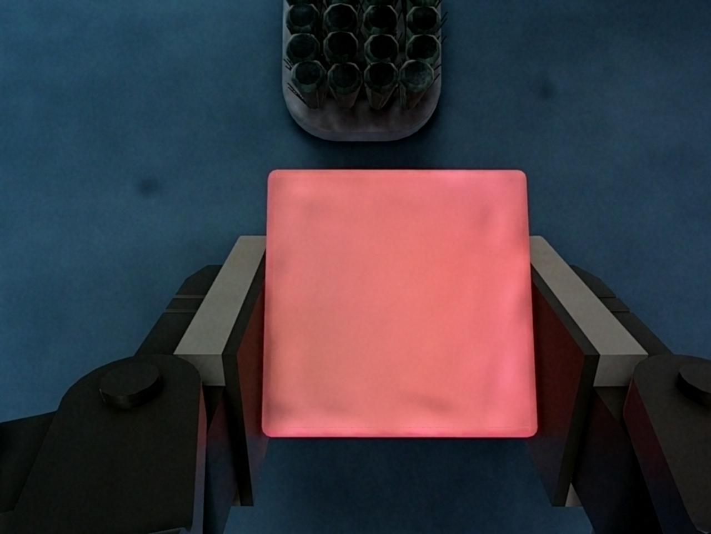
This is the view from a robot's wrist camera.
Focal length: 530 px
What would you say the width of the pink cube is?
1.4 in or so.
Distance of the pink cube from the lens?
About 2.8 in from the camera.
